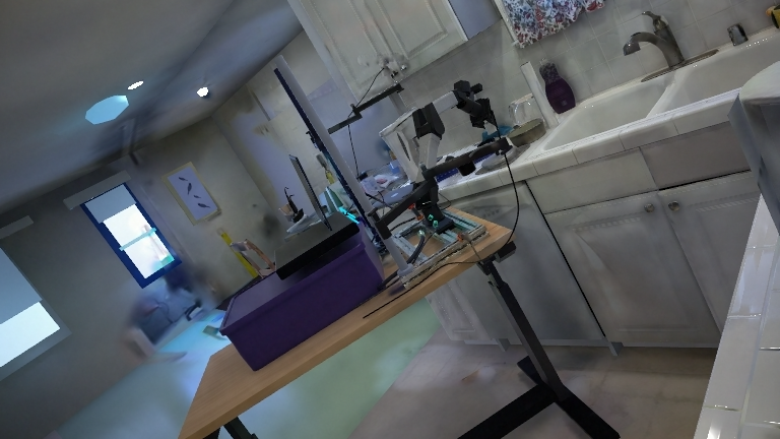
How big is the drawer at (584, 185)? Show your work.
Real size: about 41.0 cm
Opposite edges: (535, 200), (649, 167)
Size in the image = sqrt((649 - 535)^2 + (200 - 167)^2) = 119 px
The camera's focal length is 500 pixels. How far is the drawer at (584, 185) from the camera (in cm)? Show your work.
Distance from the camera = focal length * real size / size in the image = 500 * 41.0 / 119 = 172.3 cm
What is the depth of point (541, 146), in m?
1.889
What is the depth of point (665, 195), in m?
1.532
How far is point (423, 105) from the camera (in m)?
2.751
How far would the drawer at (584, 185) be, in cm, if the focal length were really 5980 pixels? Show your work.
Distance from the camera = focal length * real size / size in the image = 5980 * 41.0 / 119 = 2060.3 cm
